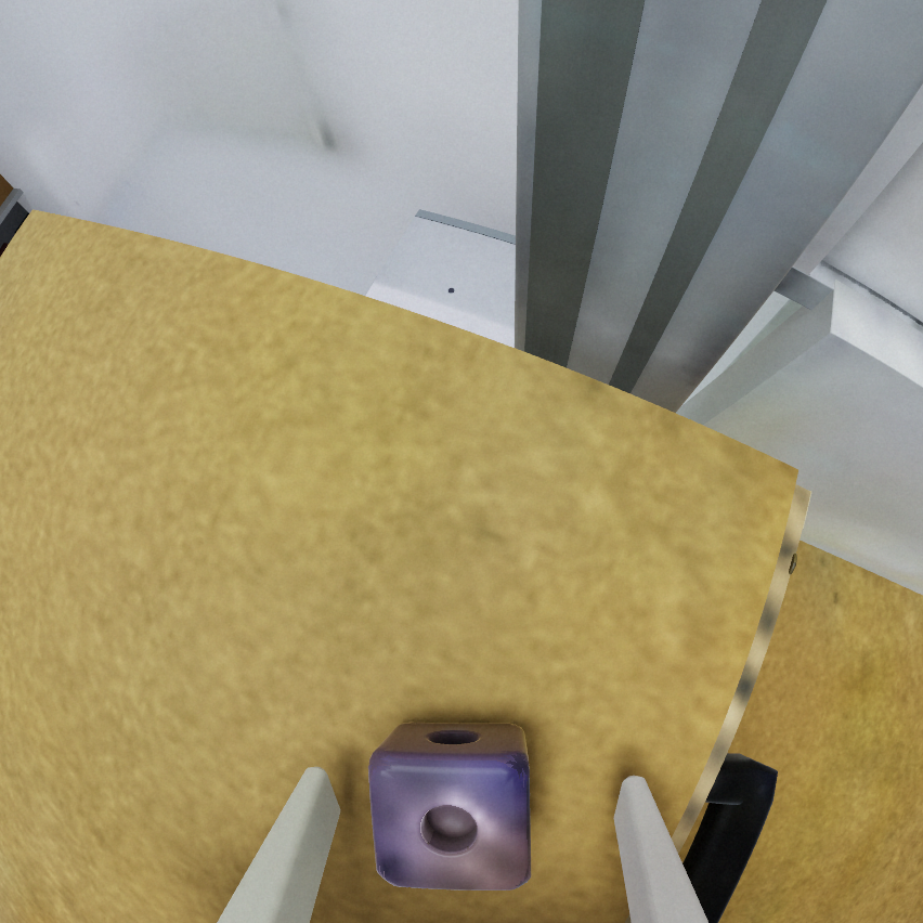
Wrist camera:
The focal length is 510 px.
1. fingertips to the surface at x=678, y=231 under 0.07m? (yes/no)
no
2. What planar nudge makes the fingers point straight at the surface at x=432, y=620?
0.012m left, then 0.030m up
3. gripper to the surface at x=517, y=225: go left or go right?
right
